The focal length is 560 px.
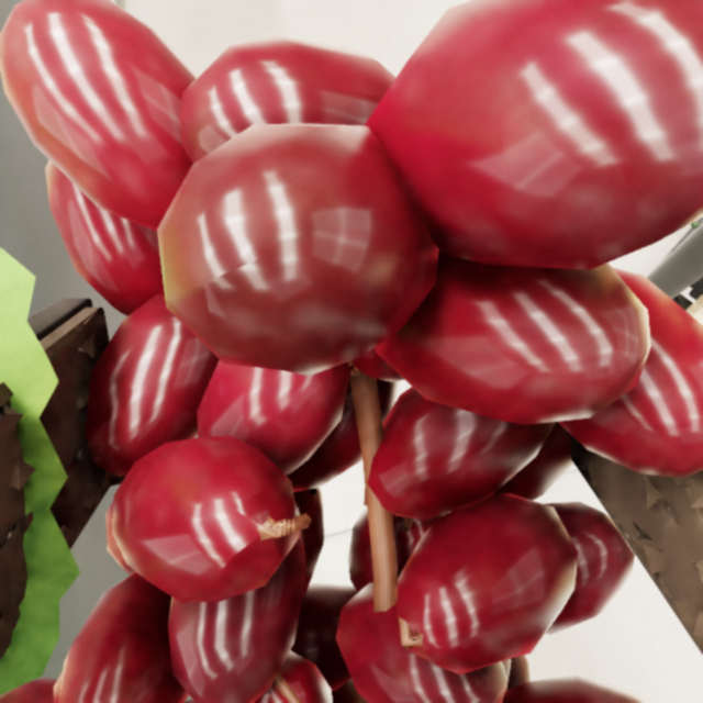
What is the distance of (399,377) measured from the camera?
6.5cm

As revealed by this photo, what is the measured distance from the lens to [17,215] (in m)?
0.554

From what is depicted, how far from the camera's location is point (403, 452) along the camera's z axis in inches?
2.66

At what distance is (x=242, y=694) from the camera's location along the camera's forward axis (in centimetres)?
6.5

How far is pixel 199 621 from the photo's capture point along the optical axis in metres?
0.065

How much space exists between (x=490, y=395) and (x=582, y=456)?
0.046 meters

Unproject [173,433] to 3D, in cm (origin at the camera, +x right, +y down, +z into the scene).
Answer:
(-2.3, 1.1, 7.2)

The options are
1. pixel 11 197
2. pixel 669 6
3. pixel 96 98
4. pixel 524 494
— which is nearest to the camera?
pixel 669 6

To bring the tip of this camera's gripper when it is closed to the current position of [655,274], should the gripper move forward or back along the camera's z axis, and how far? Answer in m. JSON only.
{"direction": "forward", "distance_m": 0.335}

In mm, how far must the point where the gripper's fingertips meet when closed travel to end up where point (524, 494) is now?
31

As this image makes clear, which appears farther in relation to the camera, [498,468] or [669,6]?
[498,468]

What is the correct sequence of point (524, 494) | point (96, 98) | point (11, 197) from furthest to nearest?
point (11, 197)
point (524, 494)
point (96, 98)

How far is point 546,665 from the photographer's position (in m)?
0.727

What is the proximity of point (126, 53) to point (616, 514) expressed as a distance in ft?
0.244

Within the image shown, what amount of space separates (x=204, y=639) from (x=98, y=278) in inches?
1.84

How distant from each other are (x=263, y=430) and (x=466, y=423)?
23 millimetres

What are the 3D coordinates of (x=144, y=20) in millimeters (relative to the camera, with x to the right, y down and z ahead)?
(-398, -637, 1075)

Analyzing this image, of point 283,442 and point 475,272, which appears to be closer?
point 475,272

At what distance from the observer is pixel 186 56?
103.9 cm

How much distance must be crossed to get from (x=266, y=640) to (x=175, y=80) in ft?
0.200

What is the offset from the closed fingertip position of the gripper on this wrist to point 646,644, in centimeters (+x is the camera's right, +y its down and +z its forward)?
(37.6, 36.8, 63.0)

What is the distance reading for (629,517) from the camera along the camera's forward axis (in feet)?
0.224

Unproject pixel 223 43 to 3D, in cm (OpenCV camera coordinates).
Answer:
(-23.6, -56.8, 103.0)

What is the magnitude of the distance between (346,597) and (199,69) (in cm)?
112.3

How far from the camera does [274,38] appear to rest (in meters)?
0.050

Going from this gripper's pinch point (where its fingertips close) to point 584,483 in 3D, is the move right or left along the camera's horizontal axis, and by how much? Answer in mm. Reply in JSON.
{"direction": "right", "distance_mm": 320}

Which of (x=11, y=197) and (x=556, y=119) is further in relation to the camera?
(x=11, y=197)
